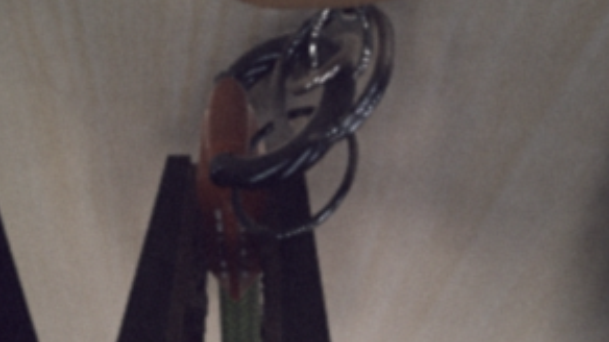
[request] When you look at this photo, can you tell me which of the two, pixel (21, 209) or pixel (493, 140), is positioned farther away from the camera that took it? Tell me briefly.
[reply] Of pixel (21, 209) and pixel (493, 140), the camera is farther from pixel (21, 209).
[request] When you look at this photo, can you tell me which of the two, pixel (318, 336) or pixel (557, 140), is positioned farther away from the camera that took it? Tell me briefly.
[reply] Of pixel (318, 336) and pixel (557, 140), the camera is farther from pixel (557, 140).
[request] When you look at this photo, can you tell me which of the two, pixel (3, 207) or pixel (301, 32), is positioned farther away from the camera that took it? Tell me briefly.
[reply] Of pixel (3, 207) and pixel (301, 32), the camera is farther from pixel (3, 207).
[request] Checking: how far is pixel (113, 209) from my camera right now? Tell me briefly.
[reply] The camera is separated from pixel (113, 209) by 0.204 m.
